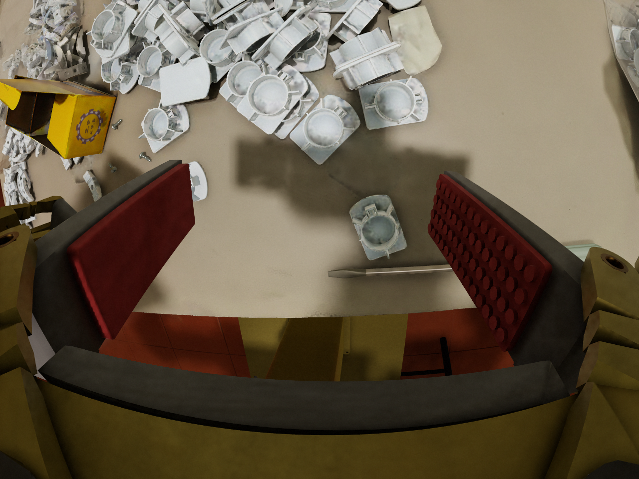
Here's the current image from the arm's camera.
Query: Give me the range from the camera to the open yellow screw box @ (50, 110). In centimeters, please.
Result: 18.6 cm.
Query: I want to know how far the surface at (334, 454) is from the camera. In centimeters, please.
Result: 1.8 cm.
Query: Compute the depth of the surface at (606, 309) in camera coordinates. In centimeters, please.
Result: 2.6 cm.
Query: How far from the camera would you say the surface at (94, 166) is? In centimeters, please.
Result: 22.5 cm.
